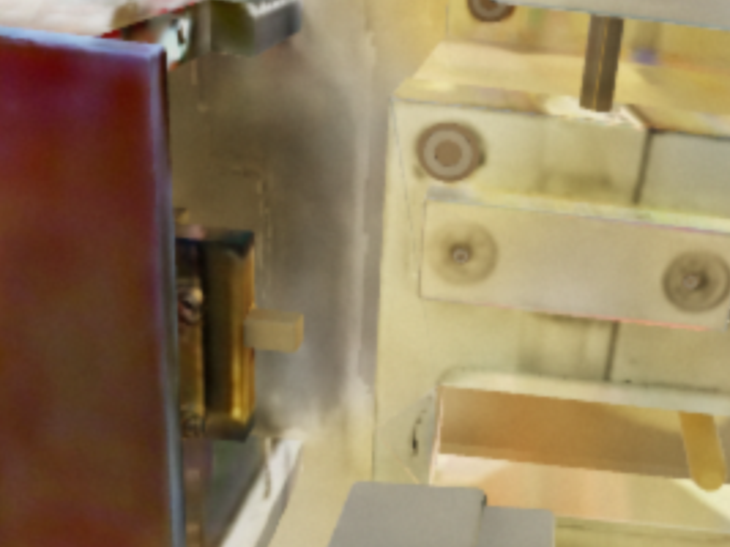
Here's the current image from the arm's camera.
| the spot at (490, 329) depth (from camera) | 5.0 inches. |
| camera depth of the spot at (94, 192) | 4.6 inches. |
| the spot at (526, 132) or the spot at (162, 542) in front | The spot at (526, 132). |
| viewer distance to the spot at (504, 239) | 4.6 inches. |
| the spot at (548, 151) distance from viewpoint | 4.5 inches. |
